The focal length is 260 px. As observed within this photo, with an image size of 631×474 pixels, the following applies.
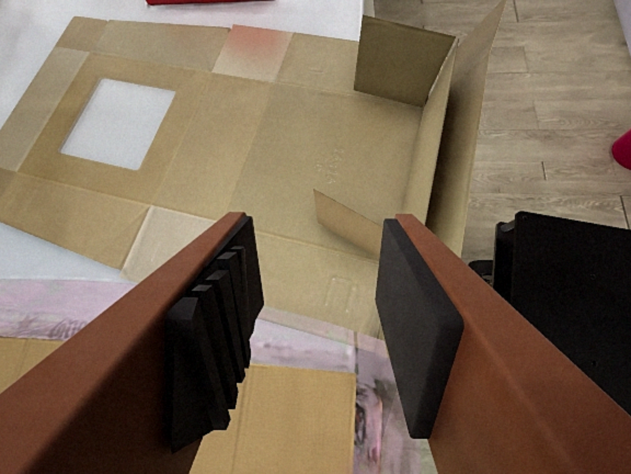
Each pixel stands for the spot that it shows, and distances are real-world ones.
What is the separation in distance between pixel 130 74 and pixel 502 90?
57.90 inches

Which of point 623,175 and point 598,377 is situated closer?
point 598,377

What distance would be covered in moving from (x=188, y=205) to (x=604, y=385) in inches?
34.04

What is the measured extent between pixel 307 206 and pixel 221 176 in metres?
0.092

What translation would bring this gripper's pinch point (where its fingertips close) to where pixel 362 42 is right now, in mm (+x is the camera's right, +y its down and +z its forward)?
(38, -168, 143)

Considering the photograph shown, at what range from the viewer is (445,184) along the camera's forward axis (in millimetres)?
186

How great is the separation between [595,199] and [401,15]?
127.0cm

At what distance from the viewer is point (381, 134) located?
250 millimetres

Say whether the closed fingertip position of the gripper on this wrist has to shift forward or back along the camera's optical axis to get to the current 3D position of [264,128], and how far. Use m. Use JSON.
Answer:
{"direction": "forward", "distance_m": 0.199}

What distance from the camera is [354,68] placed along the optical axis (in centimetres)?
27.4

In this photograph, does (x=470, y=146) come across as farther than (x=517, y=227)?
No

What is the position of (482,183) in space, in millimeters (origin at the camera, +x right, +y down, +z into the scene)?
(716, -228, 1060)

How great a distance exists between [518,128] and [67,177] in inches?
58.53

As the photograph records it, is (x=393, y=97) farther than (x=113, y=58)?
No

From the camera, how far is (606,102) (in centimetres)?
108.4

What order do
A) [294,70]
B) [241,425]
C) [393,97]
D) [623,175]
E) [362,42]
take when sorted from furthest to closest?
[623,175] → [294,70] → [393,97] → [362,42] → [241,425]

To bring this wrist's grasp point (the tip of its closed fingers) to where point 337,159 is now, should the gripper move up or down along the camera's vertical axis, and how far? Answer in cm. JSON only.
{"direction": "up", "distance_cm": 8.1}

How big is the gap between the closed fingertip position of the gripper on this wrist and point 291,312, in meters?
0.160

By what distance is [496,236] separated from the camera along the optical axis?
71.5 centimetres

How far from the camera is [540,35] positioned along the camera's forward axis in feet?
3.976

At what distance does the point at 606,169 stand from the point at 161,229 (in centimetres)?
158.3

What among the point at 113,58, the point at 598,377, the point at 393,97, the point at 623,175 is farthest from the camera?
the point at 623,175

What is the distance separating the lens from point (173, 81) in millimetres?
297

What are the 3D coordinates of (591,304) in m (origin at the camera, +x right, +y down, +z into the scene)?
(0.642, 0.155, 0.565)

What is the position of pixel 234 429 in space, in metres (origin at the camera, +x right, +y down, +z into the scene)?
(-0.048, 0.118, 0.163)

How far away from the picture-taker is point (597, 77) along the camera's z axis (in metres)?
1.120

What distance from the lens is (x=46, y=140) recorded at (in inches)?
11.64
